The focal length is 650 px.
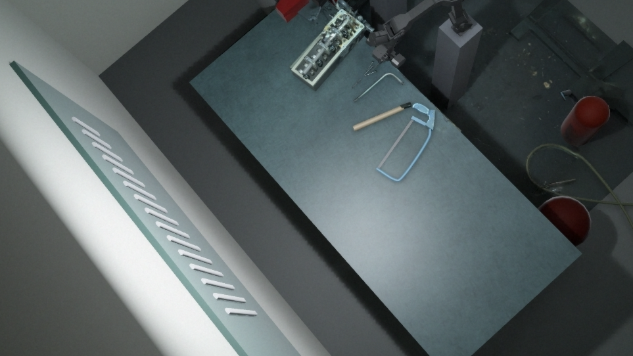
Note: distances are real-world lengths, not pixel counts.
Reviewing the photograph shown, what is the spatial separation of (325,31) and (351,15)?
0.480 ft

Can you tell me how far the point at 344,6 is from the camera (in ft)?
9.556

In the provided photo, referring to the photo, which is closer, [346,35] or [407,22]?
[407,22]

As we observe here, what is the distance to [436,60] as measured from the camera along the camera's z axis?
330.4cm

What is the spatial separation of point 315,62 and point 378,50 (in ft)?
0.930

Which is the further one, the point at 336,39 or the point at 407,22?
the point at 336,39

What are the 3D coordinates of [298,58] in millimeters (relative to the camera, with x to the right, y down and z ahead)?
(-79, -534, 2917)

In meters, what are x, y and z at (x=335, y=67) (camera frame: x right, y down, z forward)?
(0.087, -0.505, 2.968)

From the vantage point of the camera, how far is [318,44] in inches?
113.02

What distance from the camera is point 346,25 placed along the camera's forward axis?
290.2 cm

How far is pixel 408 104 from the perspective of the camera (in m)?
2.874

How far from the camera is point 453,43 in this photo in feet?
9.683

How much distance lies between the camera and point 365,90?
2.928 meters

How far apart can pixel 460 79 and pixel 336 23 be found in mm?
826

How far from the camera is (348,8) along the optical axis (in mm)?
2924

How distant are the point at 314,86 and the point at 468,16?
0.745m
